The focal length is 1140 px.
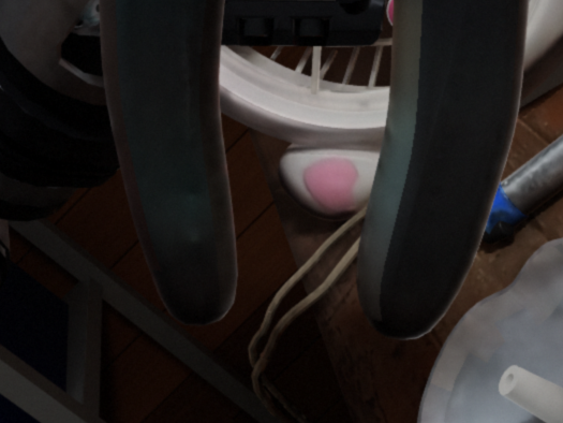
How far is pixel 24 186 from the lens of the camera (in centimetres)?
36.7

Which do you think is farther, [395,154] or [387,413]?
[387,413]

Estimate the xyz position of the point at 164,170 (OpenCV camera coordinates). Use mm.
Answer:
(-15, -5, 149)

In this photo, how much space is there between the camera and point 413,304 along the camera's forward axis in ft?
0.526

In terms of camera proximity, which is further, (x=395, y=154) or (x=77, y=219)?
(x=77, y=219)

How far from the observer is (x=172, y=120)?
14.5 centimetres

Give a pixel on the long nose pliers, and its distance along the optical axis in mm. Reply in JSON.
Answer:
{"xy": [433, 171], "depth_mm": 151}

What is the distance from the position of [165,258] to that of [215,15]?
0.034m

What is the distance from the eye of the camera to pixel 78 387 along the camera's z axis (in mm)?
1282

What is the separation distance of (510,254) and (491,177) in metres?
0.317

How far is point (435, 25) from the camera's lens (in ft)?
0.465

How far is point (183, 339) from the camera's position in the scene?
1604 millimetres

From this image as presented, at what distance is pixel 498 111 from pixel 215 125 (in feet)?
0.121

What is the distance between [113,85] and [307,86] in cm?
41.8

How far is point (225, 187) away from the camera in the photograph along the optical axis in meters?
0.154

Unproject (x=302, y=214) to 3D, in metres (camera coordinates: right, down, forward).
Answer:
(0.012, 0.002, 0.655)

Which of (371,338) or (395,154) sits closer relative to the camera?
(395,154)

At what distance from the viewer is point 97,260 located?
1.570 metres
